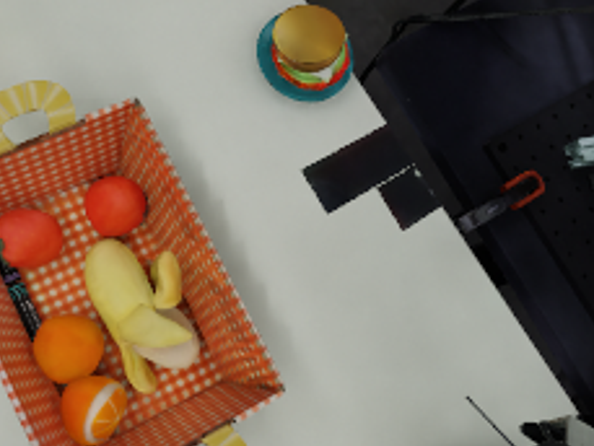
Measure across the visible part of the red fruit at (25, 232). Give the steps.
True size ≈ 4.9 cm
Endpoints: (25, 208), (25, 269)
Size in pixels = 269 - 208 = 61 px
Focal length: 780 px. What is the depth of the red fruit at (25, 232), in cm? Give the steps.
Depth = focal length · true size / size in pixels = 780 · 4.9 / 61 = 62.7 cm
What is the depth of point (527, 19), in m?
0.855
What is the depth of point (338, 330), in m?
0.718
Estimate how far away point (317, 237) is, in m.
0.735
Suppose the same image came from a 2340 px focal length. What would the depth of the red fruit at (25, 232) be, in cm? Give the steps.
Depth = focal length · true size / size in pixels = 2340 · 4.9 / 61 = 188.0 cm
